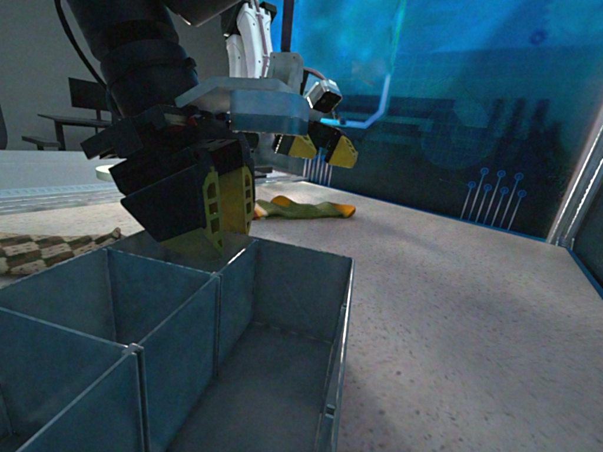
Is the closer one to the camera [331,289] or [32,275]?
[32,275]

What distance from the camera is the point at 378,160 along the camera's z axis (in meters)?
0.870

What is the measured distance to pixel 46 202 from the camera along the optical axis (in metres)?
0.450

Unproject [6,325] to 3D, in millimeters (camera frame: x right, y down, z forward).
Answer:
(-121, 41, 114)

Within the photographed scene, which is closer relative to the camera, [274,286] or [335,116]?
[274,286]

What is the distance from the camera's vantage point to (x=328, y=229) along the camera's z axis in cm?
50.6

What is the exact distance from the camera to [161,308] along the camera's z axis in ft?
0.573

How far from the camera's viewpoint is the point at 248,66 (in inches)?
24.09

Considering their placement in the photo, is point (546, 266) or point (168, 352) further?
point (546, 266)

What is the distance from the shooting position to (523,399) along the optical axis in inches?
7.95

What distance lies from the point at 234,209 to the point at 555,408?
280 mm

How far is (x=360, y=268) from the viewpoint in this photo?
371 millimetres

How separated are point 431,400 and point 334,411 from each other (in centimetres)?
14.1

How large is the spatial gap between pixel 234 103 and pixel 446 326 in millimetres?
273

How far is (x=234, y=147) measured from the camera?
220 mm

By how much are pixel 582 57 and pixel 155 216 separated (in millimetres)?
868

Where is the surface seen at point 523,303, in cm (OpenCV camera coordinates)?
(27.1, 9.5, 33.8)
